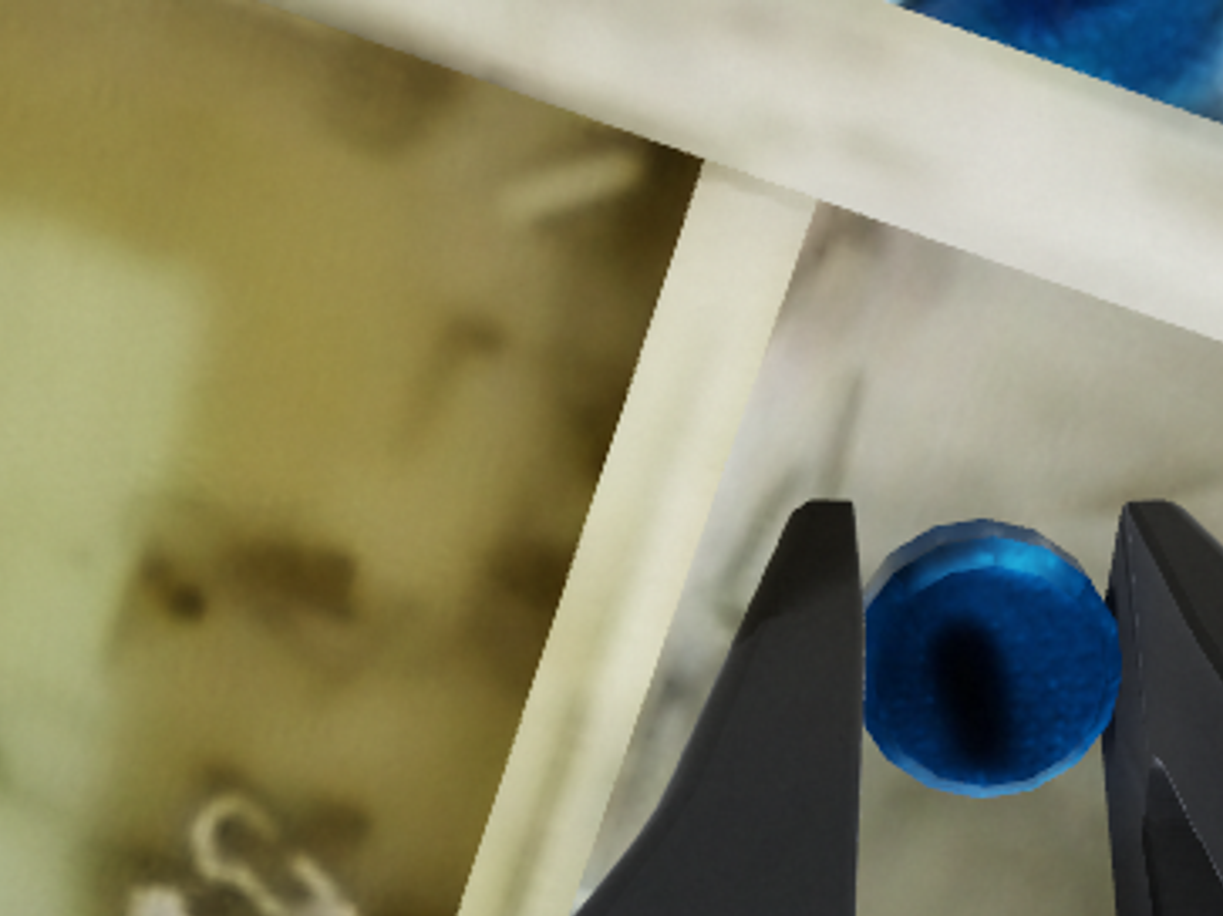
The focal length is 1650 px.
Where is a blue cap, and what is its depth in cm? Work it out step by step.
Position in the image: (1036, 655)
Edges: (992, 519), (992, 798)
Size in pixels = 798 - 519 = 279 px
Actual size: about 1.6 cm
Distance = focal length * actual size / size in pixels = 1650 * 1.6 / 279 = 9.5 cm
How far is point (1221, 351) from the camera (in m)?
0.10
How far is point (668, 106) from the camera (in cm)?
6.2
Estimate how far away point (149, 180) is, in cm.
9.6
